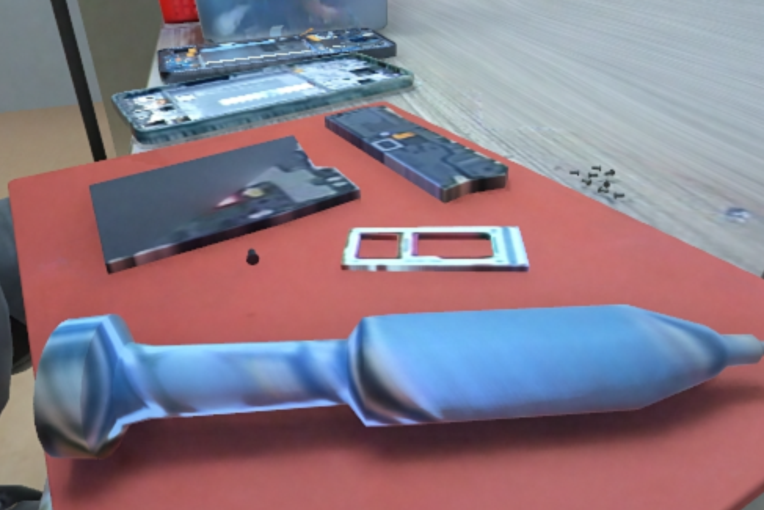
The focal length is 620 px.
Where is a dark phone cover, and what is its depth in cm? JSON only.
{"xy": [123, 218], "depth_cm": 13.7}
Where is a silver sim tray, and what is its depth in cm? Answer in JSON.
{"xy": [504, 259], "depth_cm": 11.9}
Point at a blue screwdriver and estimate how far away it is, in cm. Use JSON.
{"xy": [570, 363], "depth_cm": 7.8}
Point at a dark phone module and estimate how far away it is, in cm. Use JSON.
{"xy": [455, 173], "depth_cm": 15.0}
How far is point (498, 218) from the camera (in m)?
0.137
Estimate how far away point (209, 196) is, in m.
0.146
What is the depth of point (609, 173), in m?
0.244
